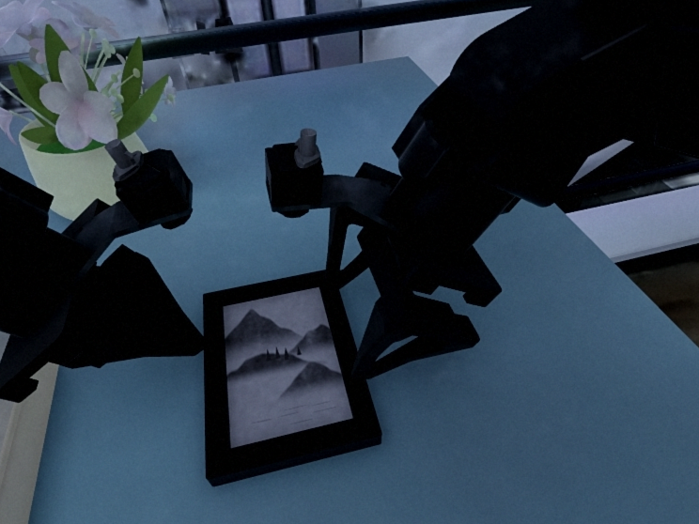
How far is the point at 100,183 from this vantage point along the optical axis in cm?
43.9

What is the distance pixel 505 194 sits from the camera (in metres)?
0.23

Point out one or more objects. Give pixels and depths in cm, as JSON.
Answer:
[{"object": "flower pot", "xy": [72, 131], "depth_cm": 40.3}]

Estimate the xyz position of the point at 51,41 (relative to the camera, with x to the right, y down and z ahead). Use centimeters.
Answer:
(-26.7, -19.7, 39.6)

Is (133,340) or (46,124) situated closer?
(133,340)

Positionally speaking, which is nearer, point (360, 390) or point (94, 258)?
point (94, 258)

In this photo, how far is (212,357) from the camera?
327 millimetres

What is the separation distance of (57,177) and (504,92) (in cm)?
42.1

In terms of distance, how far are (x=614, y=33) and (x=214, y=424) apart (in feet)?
0.99

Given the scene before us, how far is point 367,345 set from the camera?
0.25m

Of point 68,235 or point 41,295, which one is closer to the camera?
point 41,295

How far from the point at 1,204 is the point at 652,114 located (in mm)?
308

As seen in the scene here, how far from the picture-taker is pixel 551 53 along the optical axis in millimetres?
195

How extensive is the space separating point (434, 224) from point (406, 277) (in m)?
0.04

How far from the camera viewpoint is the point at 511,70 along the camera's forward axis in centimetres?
20.0

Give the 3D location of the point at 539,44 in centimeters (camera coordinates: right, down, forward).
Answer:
(8.6, -9.8, 20.1)

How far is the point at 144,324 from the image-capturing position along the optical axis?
249 mm

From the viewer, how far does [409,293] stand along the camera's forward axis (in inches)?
8.92
